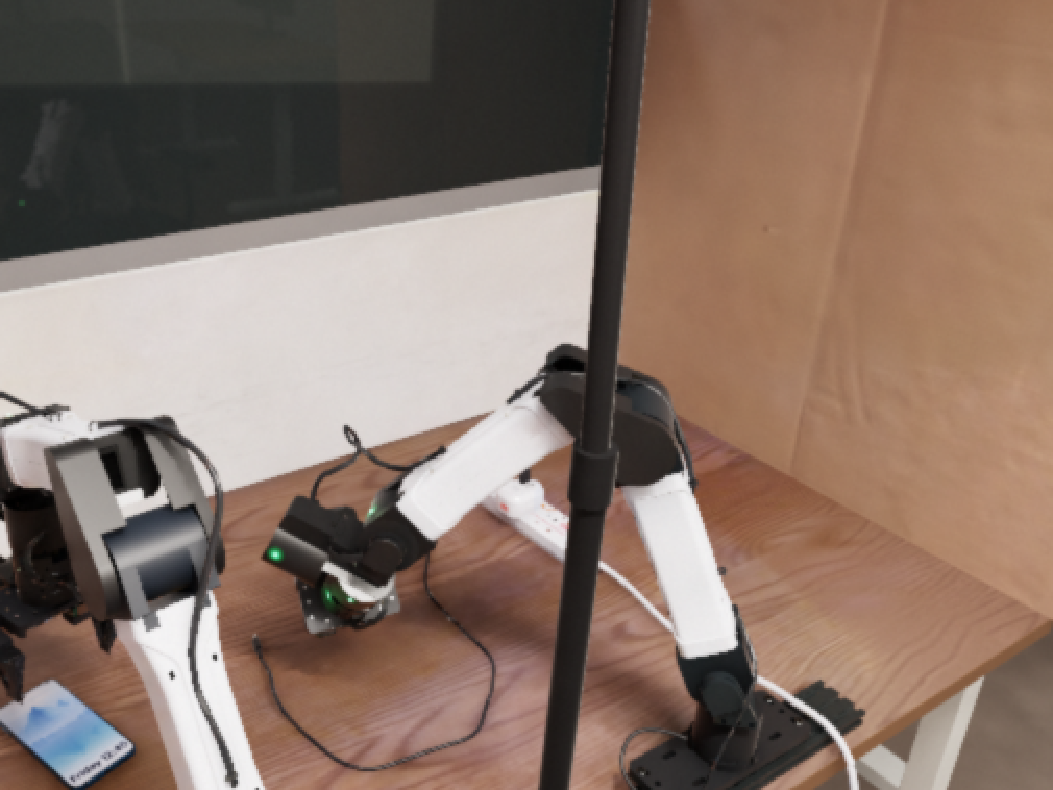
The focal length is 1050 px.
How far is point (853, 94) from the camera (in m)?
1.391
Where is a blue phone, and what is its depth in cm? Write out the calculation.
Pixel: (96, 743)
Opposite edges: (37, 762), (88, 706)
Size in pixels = √((88 − 37)² + (762 − 706)²) = 76 px
True size ≈ 7.8 cm
Distance = focal length × true size / size in pixels = 1050 × 7.8 / 76 = 107.8 cm
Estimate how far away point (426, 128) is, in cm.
156.2
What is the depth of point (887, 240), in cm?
139.8
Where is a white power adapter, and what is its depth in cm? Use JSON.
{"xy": [528, 495], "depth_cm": 144.5}
